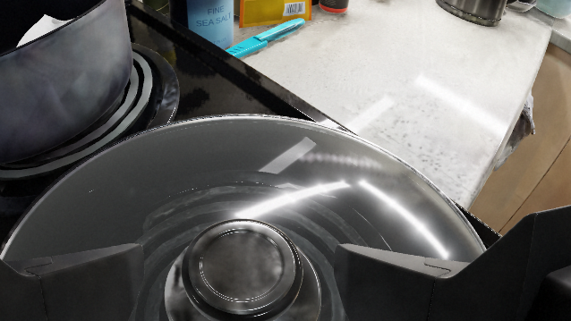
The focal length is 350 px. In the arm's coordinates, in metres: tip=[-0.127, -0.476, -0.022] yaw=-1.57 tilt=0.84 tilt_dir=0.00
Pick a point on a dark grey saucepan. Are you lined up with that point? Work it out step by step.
Dark grey saucepan: at (19, 92)
Going straight down, the gripper lands at: (239, 277)
Gap right in the picture ≈ -0.130 m
Gap up in the picture ≈ 0.100 m
Picture right, in the arm's axes = (cos(yaw), sin(yaw)) = (cos(-1.57), sin(-1.57)) = (0.001, -1.000)
Picture up, in the arm's axes = (-sin(yaw), cos(yaw)) = (1.000, 0.001)
Move = gap right * picture right + gap up * picture up = -0.130 * (0.001, -1.000) + 0.100 * (1.000, 0.001) = (0.100, 0.130) m
New position = tip + move = (-0.127, -0.476) + (0.100, 0.130) = (-0.027, -0.346) m
Length of the move = sqrt(0.100^2 + 0.130^2) = 0.164 m
Lined up (within 0.02 m)? 0.164 >= 0.02, so no
